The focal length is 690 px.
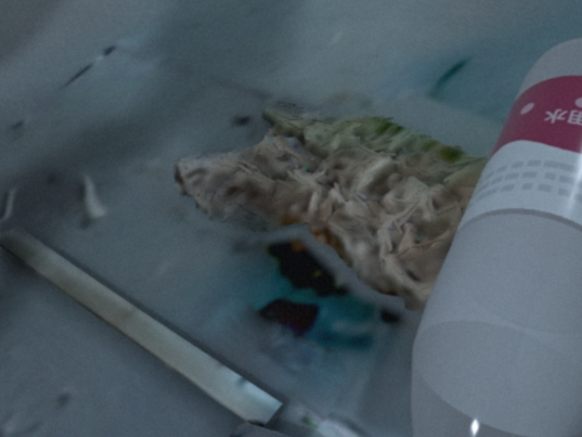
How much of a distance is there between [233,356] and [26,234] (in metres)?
0.129

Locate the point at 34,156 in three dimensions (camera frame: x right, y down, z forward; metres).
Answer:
(-0.146, -0.035, 0.395)

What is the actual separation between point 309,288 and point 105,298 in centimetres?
9.0

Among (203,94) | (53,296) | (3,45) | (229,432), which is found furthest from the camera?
(3,45)

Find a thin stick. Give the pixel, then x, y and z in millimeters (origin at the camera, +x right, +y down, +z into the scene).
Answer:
(233, 395), at (-22, 67, 268)

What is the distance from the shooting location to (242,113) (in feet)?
1.323

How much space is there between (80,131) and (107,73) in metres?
0.061

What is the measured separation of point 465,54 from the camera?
42.1cm

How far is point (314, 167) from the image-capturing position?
35.3cm

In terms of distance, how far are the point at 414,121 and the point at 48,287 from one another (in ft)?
0.681

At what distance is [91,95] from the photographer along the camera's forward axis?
43.3 centimetres

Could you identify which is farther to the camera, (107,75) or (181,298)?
(107,75)

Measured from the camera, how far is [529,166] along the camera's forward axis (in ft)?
0.841

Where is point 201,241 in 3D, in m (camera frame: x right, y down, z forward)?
(-0.043, 0.011, 0.335)

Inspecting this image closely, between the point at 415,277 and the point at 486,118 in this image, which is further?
the point at 486,118

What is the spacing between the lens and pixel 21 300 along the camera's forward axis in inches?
12.64

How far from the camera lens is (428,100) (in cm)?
39.3

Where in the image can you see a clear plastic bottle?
[503,313]

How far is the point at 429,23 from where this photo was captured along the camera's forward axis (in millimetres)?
450
